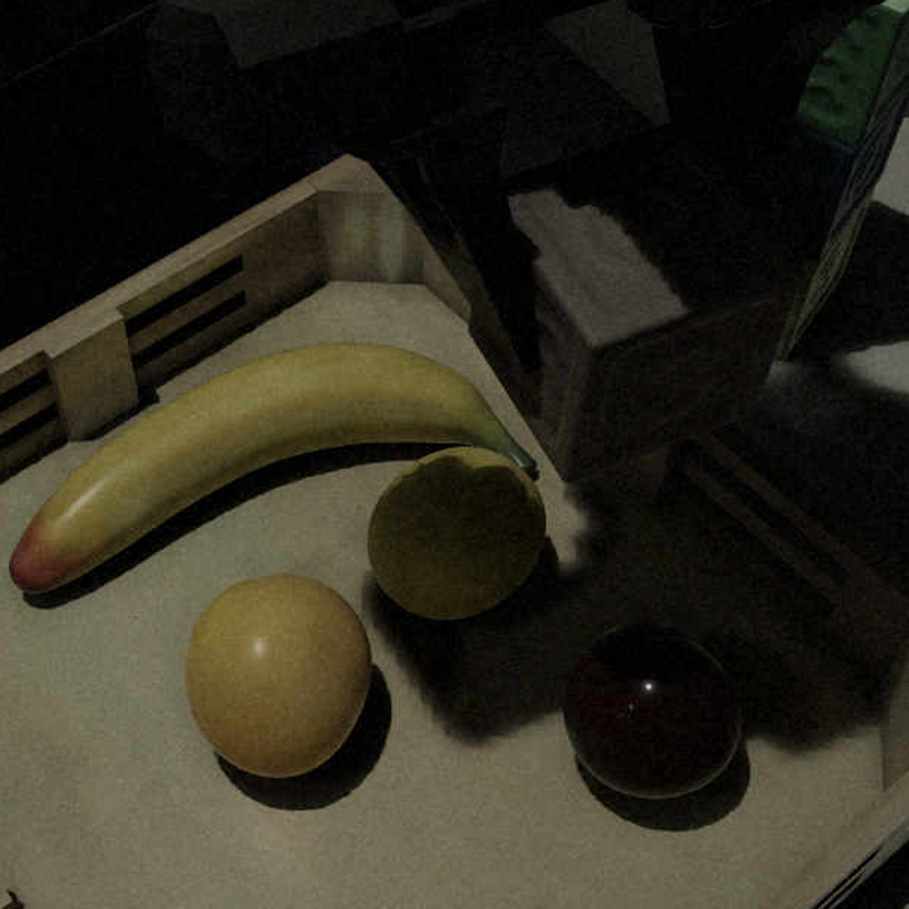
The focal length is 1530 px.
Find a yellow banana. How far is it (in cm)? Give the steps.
Position in the image: (116, 508)
Endpoints: (46, 500), (480, 394)
Span in pixels = sqrt((480 - 46)^2 + (500 - 394)^2) = 447 px
True span ≈ 15.2 cm
Depth = focal length * true span / span in pixels = 1530 * 15.2 / 447 = 52.0 cm
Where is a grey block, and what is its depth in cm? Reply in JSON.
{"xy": [638, 305], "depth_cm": 33.0}
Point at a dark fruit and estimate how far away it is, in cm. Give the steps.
Position in the image: (624, 716)
Endpoints: (584, 648), (714, 778)
Span in pixels = sqrt((714 - 584)^2 + (778 - 648)^2) = 184 px
True span ≈ 5.1 cm
Depth = focal length * true span / span in pixels = 1530 * 5.1 / 184 = 42.4 cm
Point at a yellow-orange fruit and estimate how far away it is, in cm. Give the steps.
Position in the image: (280, 662)
Endpoints: (278, 574), (278, 777)
Span in pixels = 777 - 574 = 203 px
True span ≈ 5.9 cm
Depth = focal length * true span / span in pixels = 1530 * 5.9 / 203 = 44.5 cm
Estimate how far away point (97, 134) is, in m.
1.696
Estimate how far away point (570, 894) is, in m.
0.451
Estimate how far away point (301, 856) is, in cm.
46.1
